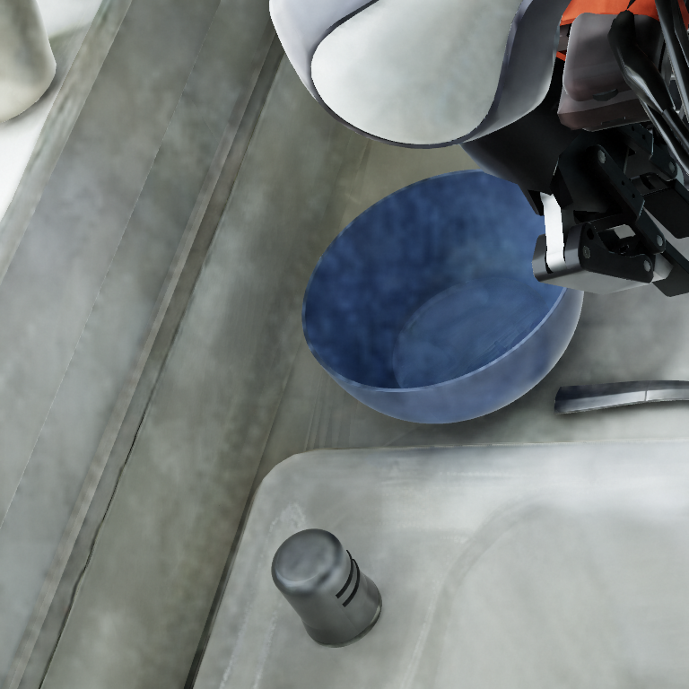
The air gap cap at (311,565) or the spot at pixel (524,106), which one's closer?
The spot at pixel (524,106).
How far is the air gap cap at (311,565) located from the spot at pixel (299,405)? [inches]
Roughly 7.4 inches.
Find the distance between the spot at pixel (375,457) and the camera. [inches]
Roughly 39.1 inches.
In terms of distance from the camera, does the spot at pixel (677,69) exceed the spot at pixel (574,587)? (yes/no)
No.
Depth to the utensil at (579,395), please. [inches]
Roughly 38.4 inches.
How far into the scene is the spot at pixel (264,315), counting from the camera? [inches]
Roughly 43.5 inches.
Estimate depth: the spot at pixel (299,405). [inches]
Roughly 42.1 inches.
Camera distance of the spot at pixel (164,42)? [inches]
Roughly 40.2 inches.
